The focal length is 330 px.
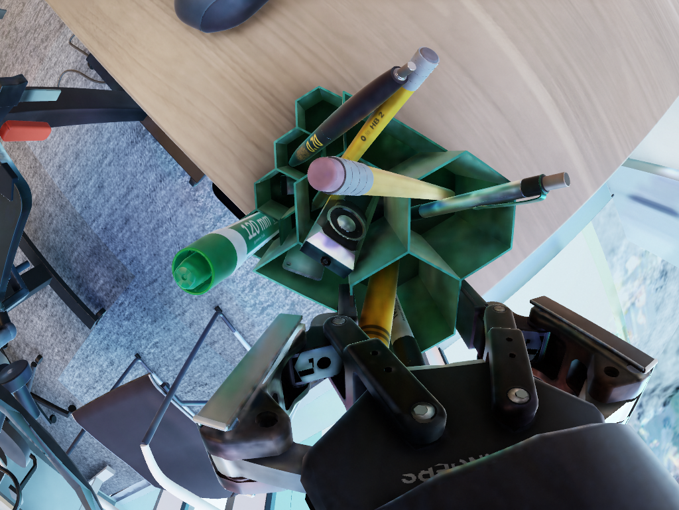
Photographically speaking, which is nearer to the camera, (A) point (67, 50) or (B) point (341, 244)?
(B) point (341, 244)

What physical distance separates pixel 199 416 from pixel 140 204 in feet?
3.66

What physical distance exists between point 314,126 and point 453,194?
0.10m

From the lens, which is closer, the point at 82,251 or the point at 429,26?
the point at 429,26

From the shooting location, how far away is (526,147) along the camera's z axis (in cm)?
21.5

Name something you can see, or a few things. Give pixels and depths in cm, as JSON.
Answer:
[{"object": "chair", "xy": [178, 469], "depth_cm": 84.2}, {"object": "dark pen", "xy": [358, 110], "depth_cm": 11.3}, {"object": "retractable pen", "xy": [508, 189], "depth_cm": 13.0}, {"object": "yellow pencil", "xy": [329, 177], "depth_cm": 6.2}, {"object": "green marker", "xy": [253, 238], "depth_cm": 14.9}]

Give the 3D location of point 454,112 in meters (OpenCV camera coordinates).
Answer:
(0.080, -0.099, 0.207)

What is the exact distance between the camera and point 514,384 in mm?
73

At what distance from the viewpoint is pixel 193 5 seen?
0.15m

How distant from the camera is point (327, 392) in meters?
1.23

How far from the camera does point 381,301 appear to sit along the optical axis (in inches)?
6.26

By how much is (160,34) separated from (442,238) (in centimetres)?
24.8

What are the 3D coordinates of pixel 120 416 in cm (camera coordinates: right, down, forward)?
(-64.2, 47.1, 74.2)

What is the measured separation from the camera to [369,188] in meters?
0.08

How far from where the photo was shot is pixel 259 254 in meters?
0.19

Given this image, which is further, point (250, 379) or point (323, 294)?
point (323, 294)

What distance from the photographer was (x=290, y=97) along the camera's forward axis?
0.20 meters

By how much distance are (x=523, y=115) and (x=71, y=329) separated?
1.73 meters
